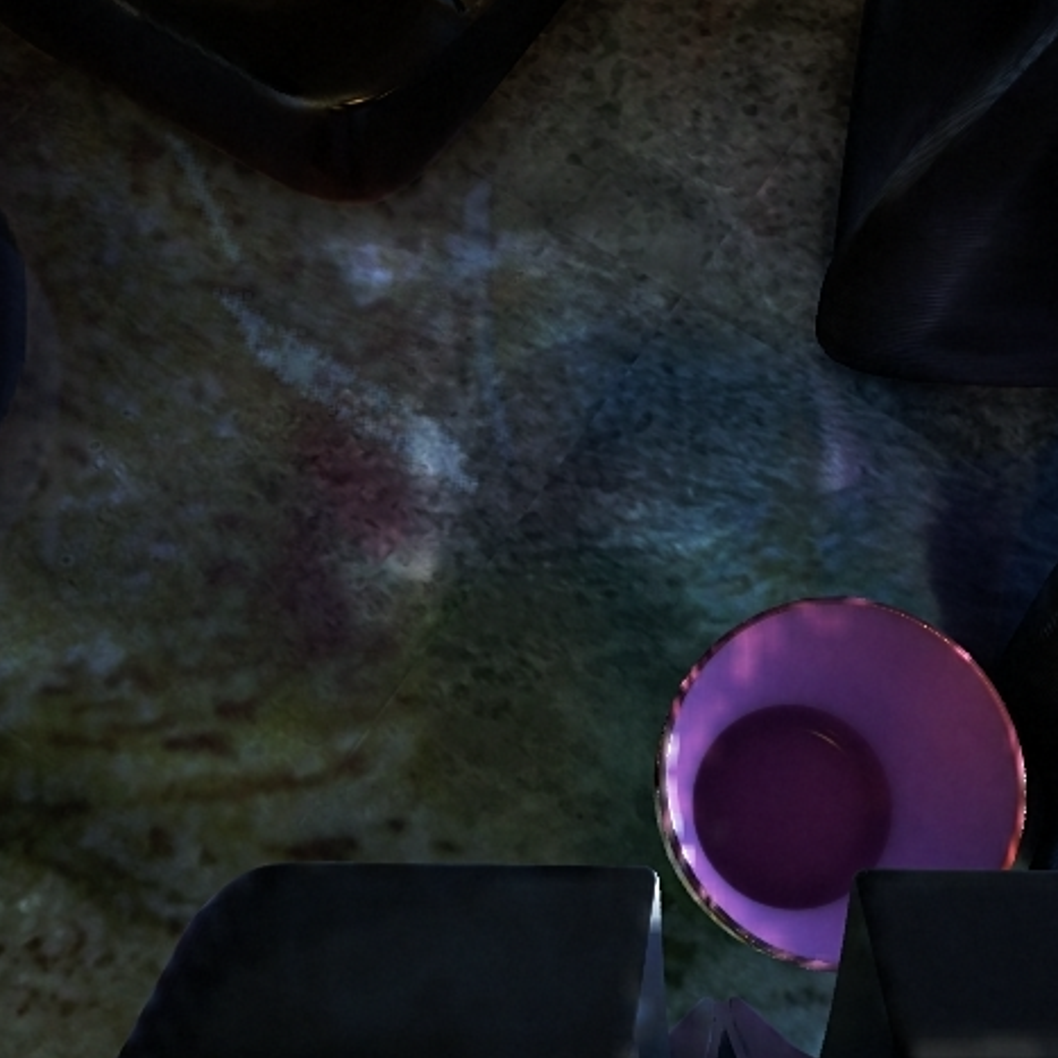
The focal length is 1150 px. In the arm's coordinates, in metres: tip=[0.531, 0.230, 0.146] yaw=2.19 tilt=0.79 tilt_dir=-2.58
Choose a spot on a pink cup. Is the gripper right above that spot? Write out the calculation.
Pink cup: pixel (757, 721)
Going straight down, the gripper lands at: (678, 960)
Offset right in the picture ≈ 0.021 m
Offset up in the picture ≈ 0.064 m
Picture right, in the arm's axes = (cos(yaw), sin(yaw)) = (cos(2.19), sin(2.19)) = (-0.580, 0.814)
Picture up, in the arm's axes = (-sin(yaw), cos(yaw)) = (-0.814, -0.580)
Move = offset right * picture right + offset up * picture up = 0.021 * (-0.580, 0.814) + 0.064 * (-0.814, -0.580) = (-0.064, -0.020) m
New position = tip + move = (0.531, 0.230) + (-0.064, -0.020) = (0.467, 0.210) m
Distance to move = sqrt((-0.064)^2 + (-0.020)^2) = 0.067 m
Lined up (within 0.02 m)? 0.067 >= 0.02, so no
